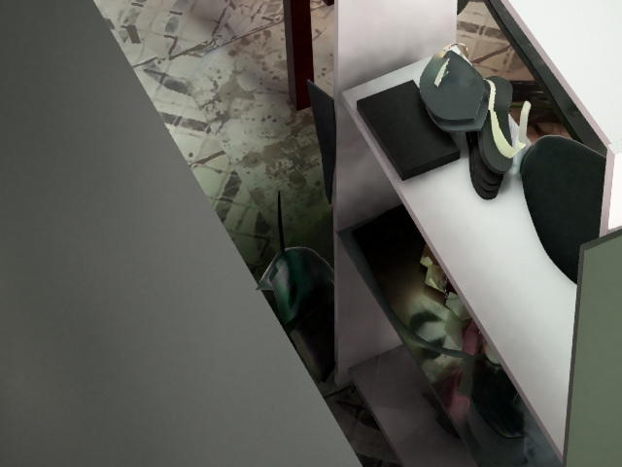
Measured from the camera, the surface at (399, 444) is 4.31 m away.
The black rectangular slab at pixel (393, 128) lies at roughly 3.74 m from the camera.
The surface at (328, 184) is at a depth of 3.99 m.
